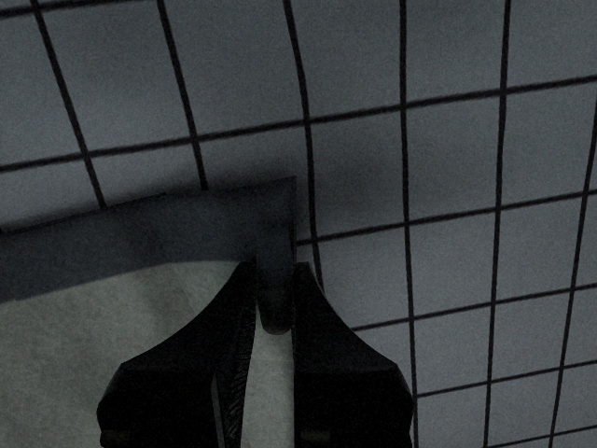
What is the depth value of point [587, 399]? No need to be exact. Don't use digits.
=> Twenty-three centimetres
How far is point [252, 199] from where the picture was taken? No need to be exact. Don't use digits.
=> Fourteen centimetres
In terms of distance from the camera, does point [509, 424] exceed point [512, 16]?
=> Yes
i need the depth for point [477, 374]
No need to be exact. Don't use digits.
=> Twenty-two centimetres
Give me the depth of point [425, 65]. No need to be exact. Don't use digits.
=> Sixteen centimetres
What's the z-distance of point [496, 7] from the camera? No need to be exact. Don't use digits.
=> Fifteen centimetres
